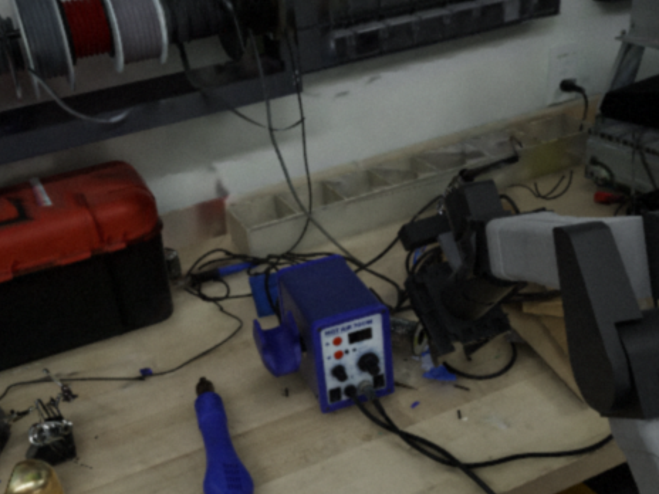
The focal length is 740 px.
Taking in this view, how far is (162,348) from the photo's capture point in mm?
1098

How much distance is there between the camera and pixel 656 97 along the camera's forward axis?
1.35m

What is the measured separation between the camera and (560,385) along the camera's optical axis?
3.164 ft

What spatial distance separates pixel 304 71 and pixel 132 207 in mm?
425

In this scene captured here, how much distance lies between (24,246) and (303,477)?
502 millimetres

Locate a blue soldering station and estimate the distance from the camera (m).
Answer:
(328, 348), 0.900 m

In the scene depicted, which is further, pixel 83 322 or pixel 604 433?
pixel 83 322

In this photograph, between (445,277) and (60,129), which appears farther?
(60,129)

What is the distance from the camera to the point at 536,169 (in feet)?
4.95

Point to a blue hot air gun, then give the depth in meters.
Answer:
(220,469), 0.814 meters

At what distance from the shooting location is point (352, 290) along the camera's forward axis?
93.9 cm

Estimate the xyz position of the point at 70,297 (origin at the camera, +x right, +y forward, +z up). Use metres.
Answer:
(-0.383, 1.070, -0.075)

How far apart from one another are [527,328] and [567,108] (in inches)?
31.70

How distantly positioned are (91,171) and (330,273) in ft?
1.52

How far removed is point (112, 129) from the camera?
1.09 m

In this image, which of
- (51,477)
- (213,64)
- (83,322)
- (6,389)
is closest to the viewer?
(51,477)

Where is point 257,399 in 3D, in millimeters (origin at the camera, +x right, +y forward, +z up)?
(-95, 979, -202)

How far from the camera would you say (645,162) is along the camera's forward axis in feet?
4.36

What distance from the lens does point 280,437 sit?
35.93 inches
